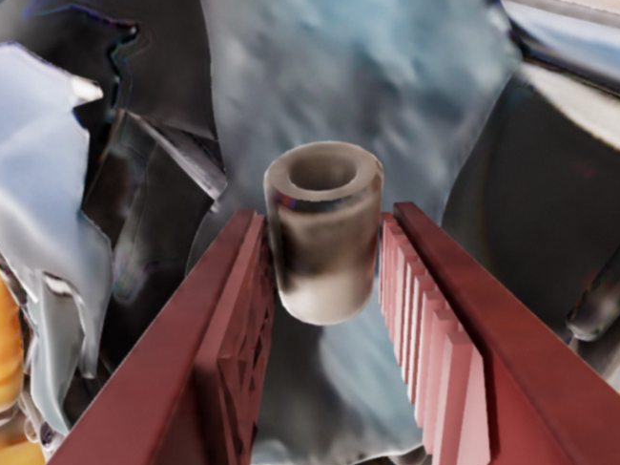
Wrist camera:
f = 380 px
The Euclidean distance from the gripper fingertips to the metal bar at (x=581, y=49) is 0.113 m.
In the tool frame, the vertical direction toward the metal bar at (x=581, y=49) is up.
